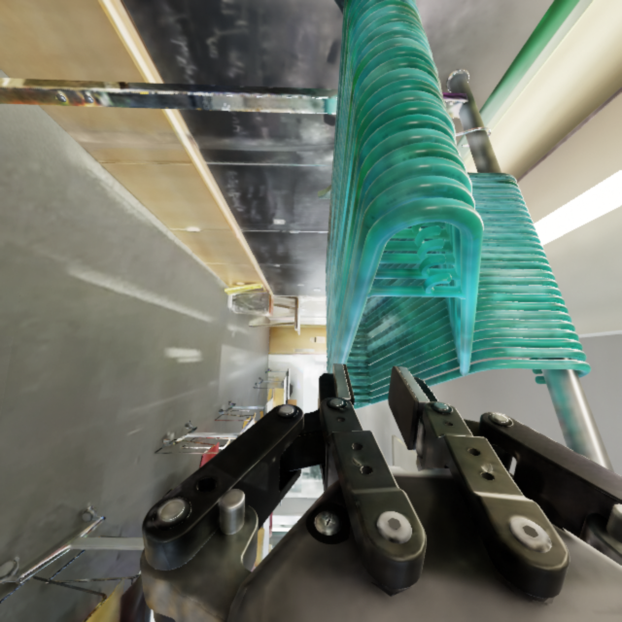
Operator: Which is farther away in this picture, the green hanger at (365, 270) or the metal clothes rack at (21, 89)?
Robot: The metal clothes rack
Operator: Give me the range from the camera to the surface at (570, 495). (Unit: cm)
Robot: 8.8 cm
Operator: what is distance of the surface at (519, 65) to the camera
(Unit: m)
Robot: 1.332 m
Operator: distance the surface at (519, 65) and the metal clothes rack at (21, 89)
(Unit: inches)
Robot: 67.3 in
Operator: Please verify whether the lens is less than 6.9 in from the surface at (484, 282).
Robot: No
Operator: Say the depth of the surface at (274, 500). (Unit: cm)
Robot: 9.9 cm
